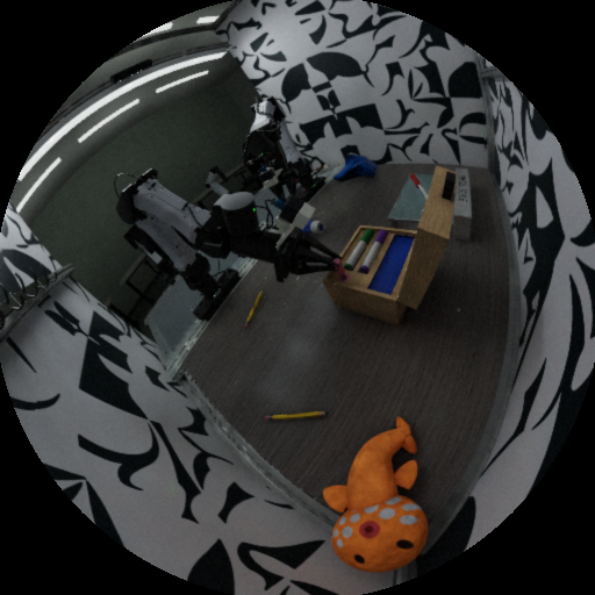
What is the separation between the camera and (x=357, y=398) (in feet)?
0.994

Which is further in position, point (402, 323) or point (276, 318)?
point (276, 318)

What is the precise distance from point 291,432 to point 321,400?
0.080m

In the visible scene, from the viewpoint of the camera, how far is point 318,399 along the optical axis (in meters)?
0.330

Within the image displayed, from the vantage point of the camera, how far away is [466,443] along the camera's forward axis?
0.575 feet

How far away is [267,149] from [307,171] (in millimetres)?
350

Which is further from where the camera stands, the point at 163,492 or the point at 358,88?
the point at 358,88

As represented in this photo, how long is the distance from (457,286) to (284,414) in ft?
1.338

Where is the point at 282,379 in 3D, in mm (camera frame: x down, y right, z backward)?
(159, -28, -385)

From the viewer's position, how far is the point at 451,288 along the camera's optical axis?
12.98 inches

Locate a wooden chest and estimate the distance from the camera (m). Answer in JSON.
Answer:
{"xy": [401, 280], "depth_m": 0.307}

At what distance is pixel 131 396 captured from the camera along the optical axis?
0.282 meters

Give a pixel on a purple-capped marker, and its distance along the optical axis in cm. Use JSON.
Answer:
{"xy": [378, 245], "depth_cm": 37.4}

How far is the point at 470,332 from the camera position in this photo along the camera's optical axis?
0.877ft

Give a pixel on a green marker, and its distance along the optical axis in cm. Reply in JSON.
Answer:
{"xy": [349, 267], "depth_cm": 37.9}

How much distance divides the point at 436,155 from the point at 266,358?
3.380 feet

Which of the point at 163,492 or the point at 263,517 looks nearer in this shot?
the point at 163,492

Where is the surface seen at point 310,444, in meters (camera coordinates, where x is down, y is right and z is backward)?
(0.240, 0.022, -0.284)

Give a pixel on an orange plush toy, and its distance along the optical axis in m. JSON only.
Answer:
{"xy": [371, 517], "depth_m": 0.125}

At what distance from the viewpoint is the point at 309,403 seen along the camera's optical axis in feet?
1.088

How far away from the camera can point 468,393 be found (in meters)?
0.217
